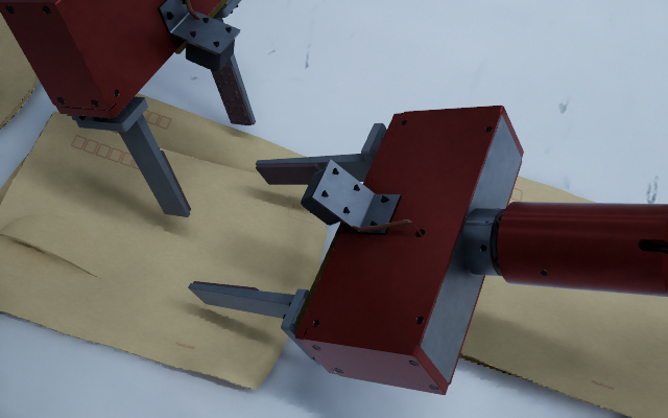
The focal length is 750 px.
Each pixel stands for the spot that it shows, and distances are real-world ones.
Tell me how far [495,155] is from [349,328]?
0.428 feet

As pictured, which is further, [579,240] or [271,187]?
[271,187]

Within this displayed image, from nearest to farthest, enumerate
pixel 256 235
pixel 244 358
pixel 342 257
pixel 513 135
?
pixel 342 257, pixel 513 135, pixel 244 358, pixel 256 235

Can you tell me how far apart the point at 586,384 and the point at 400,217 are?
0.203 metres

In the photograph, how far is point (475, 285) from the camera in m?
0.406

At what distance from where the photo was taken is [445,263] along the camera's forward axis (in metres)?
0.380

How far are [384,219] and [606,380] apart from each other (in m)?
0.217

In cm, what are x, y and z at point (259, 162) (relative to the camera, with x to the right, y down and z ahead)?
(-5.3, -3.3, 52.9)

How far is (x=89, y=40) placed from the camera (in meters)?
0.401

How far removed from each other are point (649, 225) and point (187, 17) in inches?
11.67

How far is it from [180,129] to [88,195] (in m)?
0.092

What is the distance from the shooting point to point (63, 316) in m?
0.518

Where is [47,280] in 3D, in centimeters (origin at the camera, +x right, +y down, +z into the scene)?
(-20.2, 5.0, 52.8)

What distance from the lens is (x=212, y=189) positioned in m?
0.575

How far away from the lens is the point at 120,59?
424mm

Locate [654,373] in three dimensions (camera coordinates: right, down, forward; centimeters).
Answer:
(22.0, 11.3, 51.4)

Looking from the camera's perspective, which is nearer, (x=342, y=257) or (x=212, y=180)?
(x=342, y=257)

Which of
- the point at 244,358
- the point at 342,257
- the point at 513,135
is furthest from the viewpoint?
the point at 244,358

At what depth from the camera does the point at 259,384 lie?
1.645 feet

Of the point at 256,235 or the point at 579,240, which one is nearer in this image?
the point at 579,240

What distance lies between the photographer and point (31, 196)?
55.7cm

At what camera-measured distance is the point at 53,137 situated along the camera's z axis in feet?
1.907

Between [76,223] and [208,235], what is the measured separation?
97 mm
